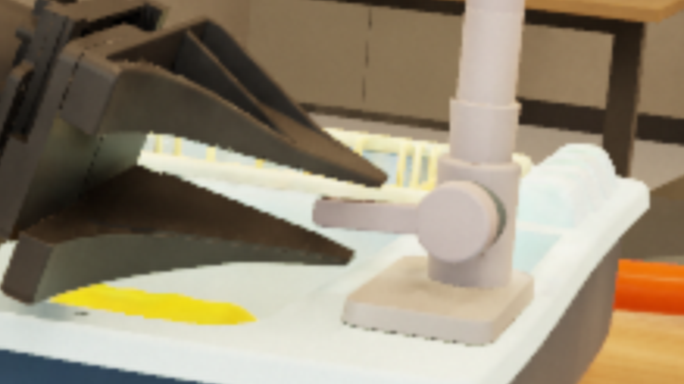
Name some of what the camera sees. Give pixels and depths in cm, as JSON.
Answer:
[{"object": "orange red toy sausage", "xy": [651, 291], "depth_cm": 95.0}, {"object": "gray faucet spout", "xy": [485, 138], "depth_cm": 59.3}]

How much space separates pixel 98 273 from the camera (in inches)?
21.68

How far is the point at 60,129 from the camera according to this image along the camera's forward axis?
52.3 centimetres

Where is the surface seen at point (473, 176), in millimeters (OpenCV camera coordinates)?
(42, -5, 592)

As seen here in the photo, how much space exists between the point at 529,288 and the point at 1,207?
185 millimetres

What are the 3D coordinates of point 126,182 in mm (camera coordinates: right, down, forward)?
(-69, -3, 596)

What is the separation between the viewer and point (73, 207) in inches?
21.95

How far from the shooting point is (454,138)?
1.964ft

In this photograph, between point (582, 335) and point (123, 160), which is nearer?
point (123, 160)

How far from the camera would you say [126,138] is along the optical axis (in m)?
0.593

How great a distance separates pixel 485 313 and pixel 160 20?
5.52 inches

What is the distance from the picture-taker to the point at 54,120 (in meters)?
0.514

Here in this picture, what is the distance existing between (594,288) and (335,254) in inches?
8.46

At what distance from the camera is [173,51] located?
0.577 metres

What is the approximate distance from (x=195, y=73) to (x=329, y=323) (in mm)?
89

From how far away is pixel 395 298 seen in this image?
578mm
